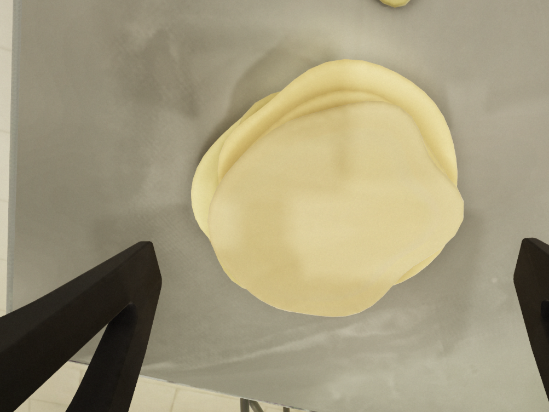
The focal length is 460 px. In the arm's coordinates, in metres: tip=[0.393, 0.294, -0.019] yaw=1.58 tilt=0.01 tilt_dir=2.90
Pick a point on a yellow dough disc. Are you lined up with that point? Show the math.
Yellow dough disc: pixel (293, 233)
Where the gripper would land: (336, 217)
Offset right in the image ≈ -0.012 m
Offset up in the image ≈ -0.006 m
Image right, in the arm's axes = (cos(yaw), sin(yaw)) = (cos(1.58), sin(1.58)) = (-0.009, 1.000)
Image up, in the arm's axes = (-sin(yaw), cos(yaw)) = (-1.000, -0.009)
Move = offset right × image right + offset up × image up = -0.012 × (-0.009, 1.000) + (-0.006) × (-1.000, -0.009) = (0.006, -0.012) m
Target = tip + move = (0.393, 0.294) + (0.006, -0.012) = (0.399, 0.282) m
Distance to move = √(0.006² + (-0.012)²) = 0.013 m
Lined up (within 0.02 m)? 0.013 < 0.02, so yes
